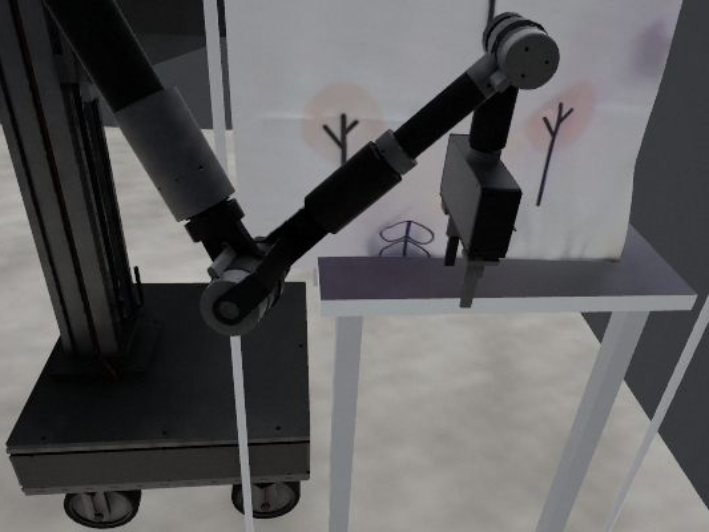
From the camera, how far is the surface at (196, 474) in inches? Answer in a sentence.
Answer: The surface at (196, 474) has a depth from the camera of 46.0 inches.
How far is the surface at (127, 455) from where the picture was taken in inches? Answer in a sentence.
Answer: In camera coordinates, the surface at (127, 455) has a depth of 44.3 inches.
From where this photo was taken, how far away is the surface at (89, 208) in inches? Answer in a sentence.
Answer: From the lens, the surface at (89, 208) is about 41.4 inches away.
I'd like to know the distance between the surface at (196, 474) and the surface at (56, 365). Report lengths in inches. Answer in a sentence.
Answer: The actual distance between the surface at (196, 474) and the surface at (56, 365) is close to 14.4 inches.
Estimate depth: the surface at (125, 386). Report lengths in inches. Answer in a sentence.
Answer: The camera is separated from the surface at (125, 386) by 48.1 inches.
